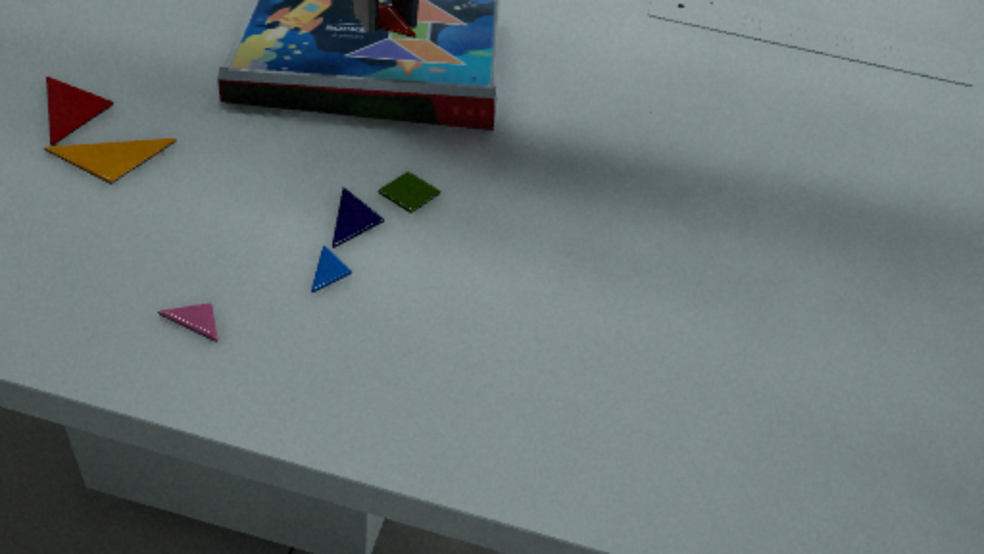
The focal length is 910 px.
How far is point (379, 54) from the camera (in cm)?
67.7
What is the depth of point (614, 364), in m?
0.512
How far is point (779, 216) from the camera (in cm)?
62.6
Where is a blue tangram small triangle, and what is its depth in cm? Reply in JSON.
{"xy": [333, 268], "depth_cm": 53.7}
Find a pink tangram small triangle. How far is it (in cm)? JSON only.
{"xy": [193, 314], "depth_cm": 49.9}
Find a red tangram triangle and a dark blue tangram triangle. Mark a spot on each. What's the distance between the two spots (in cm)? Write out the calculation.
Red tangram triangle: at (60, 100), depth ≈ 62.5 cm
Dark blue tangram triangle: at (350, 216), depth ≈ 57.2 cm
Offset in the image plane ≈ 22.3 cm
Depth offset = 62.5 − 57.2 = 5.3 cm
Total distance = √(offset in the image plane² + depth offset²) = √(22.3² + 5.3²) = 22.9 cm
